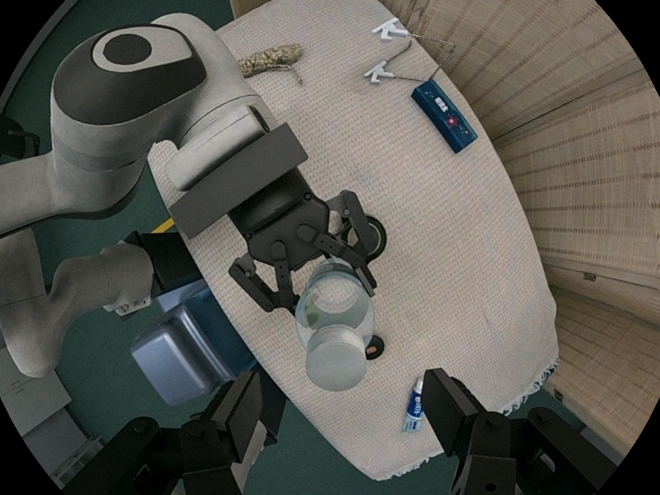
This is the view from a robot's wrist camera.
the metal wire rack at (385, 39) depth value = 12.3 inches.
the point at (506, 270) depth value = 19.5 inches.
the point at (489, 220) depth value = 19.2 inches.
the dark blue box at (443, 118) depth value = 17.2 inches.
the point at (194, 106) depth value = 5.6 inches.
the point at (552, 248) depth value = 21.5 inches.
